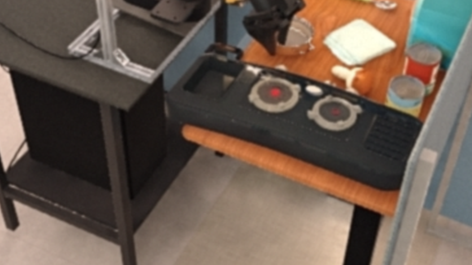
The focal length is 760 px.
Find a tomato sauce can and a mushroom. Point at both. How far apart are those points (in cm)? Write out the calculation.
Tomato sauce can: at (416, 68), depth: about 140.1 cm
Mushroom: at (357, 81), depth: about 140.5 cm
Gap across the image: about 11.2 cm
Depth gap = 140.5 - 140.1 = 0.4 cm
Total distance = sqrt(gap across the image^2 + depth gap^2) = sqrt(11.2^2 + 0.4^2) = 11.2 cm
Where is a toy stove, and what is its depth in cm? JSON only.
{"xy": [274, 96], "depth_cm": 134.6}
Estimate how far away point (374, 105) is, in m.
1.353
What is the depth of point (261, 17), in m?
1.403
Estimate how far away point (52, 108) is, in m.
1.725
